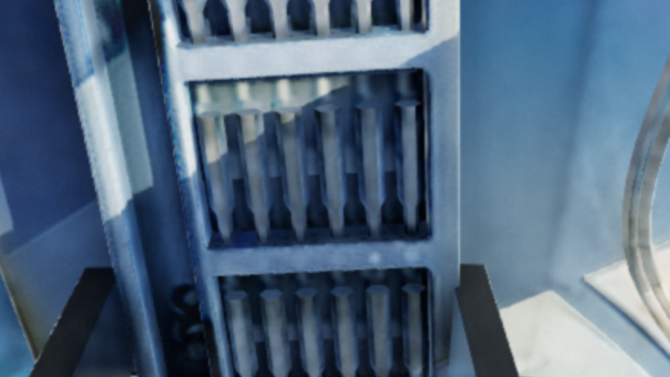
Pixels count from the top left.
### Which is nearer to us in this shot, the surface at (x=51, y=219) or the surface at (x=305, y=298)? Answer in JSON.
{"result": "surface at (x=305, y=298)"}

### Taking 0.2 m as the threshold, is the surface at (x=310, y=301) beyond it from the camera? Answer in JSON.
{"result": false}

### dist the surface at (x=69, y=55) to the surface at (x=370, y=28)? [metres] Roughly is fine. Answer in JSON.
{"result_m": 0.05}

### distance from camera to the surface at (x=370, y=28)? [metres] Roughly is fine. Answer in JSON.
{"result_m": 0.12}

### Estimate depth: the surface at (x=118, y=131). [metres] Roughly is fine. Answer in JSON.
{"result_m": 0.13}

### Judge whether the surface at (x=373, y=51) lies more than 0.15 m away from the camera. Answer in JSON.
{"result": false}

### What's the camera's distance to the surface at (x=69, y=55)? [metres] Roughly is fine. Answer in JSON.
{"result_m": 0.12}

